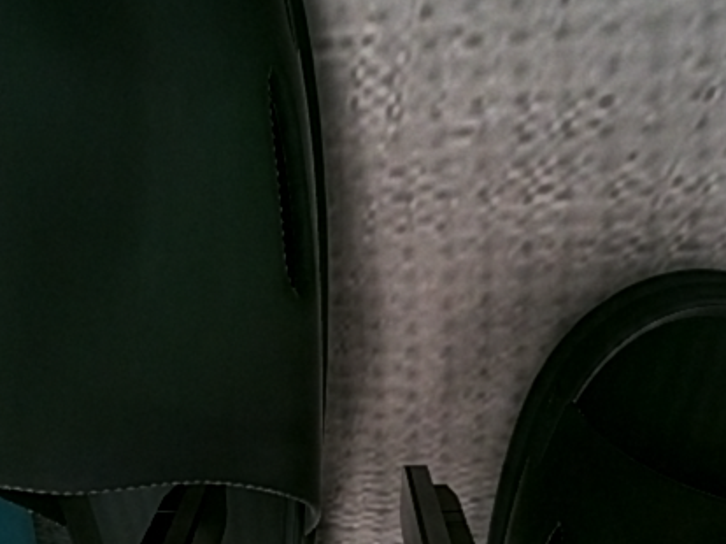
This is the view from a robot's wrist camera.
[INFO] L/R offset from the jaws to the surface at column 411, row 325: 3.2 centimeters to the right
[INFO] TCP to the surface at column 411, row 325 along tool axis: 3.9 centimeters
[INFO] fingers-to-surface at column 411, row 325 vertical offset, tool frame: 3.8 centimeters up
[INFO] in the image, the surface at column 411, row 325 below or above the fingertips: above
